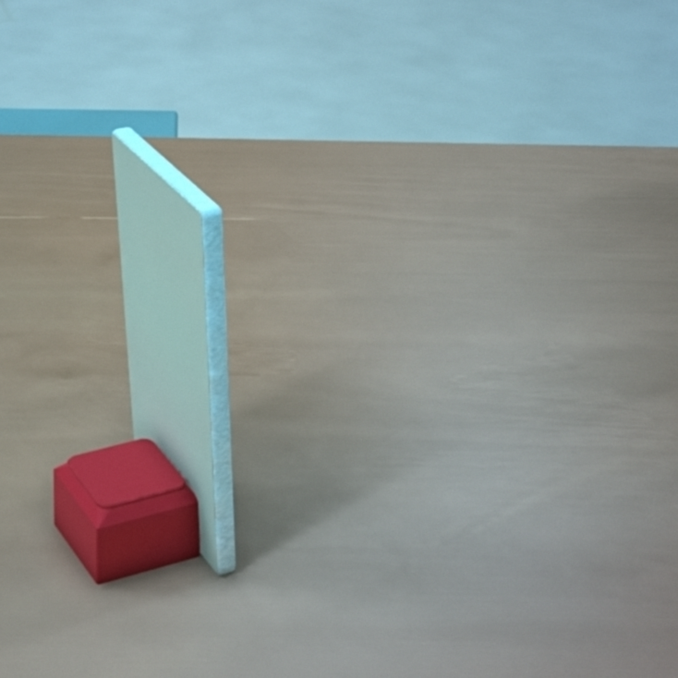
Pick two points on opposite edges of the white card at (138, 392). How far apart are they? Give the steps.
Physical size ~ 12.3 cm
Edges: (128, 127), (145, 571)
Size in the image = sqrt((145 - 128)**2 + (571 - 127)**2) = 444 px
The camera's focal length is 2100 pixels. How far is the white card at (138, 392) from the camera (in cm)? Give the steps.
Distance from the camera = focal length * physical size / size in the image = 2100 * 12.3 / 444 = 58.2 cm
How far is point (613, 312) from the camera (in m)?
0.71
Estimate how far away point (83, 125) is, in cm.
128.8
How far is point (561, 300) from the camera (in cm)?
71.8
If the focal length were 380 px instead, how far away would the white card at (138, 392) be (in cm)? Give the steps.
Distance from the camera = focal length * physical size / size in the image = 380 * 12.3 / 444 = 10.5 cm
